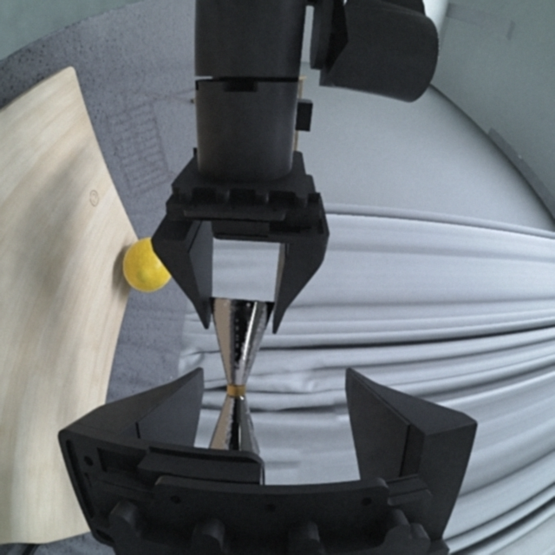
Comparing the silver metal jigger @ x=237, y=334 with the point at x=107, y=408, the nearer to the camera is the point at x=107, y=408.
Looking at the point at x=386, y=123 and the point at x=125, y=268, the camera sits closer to the point at x=125, y=268.
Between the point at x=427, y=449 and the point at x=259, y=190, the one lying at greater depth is the point at x=259, y=190.
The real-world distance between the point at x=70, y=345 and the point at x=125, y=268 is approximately 11.8 cm.
